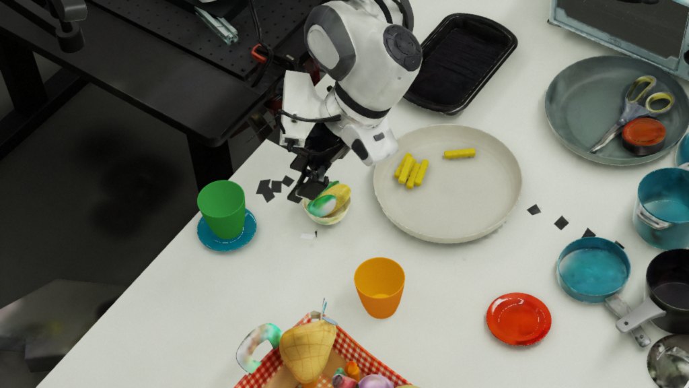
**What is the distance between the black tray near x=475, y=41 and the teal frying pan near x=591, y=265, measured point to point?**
About 0.54 meters, straight-line.

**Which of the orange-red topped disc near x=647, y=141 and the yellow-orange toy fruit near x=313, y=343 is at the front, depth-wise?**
That would be the yellow-orange toy fruit.

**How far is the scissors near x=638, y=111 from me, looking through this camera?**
Somewhere near 2.10 meters.

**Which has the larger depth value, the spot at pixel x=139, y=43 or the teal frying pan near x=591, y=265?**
The spot at pixel x=139, y=43 sits farther back.

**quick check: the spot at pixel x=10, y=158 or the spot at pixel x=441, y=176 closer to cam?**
The spot at pixel x=441, y=176 is closer.

